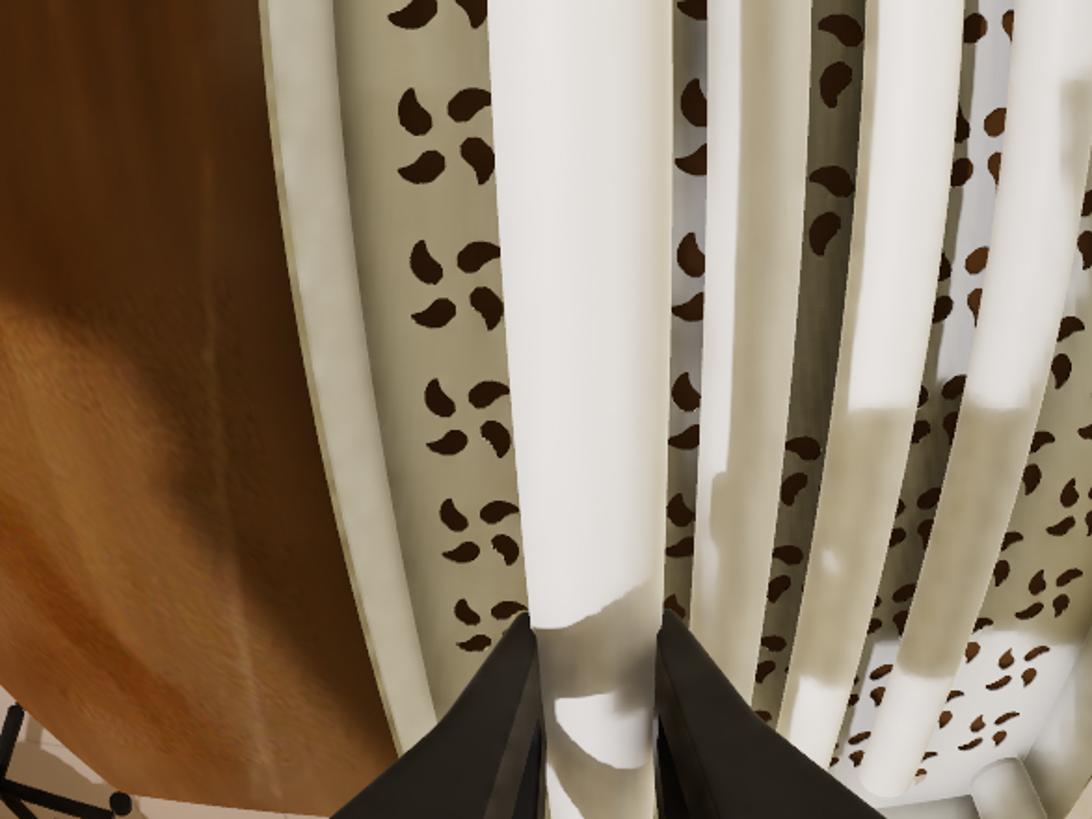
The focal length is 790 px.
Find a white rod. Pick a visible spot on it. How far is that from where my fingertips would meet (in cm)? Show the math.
Where the fingertips would meet: at (597, 643), depth ~ 11.1 cm
White rod: at (581, 334), depth ~ 7.3 cm
Forward = object depth - fingertip depth = 7.3 - 11.1 = -3.8 cm
Right of the fingertips ~ -0.1 cm
Down from the fingertips ~ -3.8 cm
Straight-line distance = sqrt(forward**2 + right**2 + down**2) = sqrt((-3.8)**2 + (-0.1)**2 + (-3.8)**2) = 5.4 cm
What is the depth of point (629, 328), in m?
0.074
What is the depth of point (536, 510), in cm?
8.6
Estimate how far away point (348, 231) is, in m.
0.140
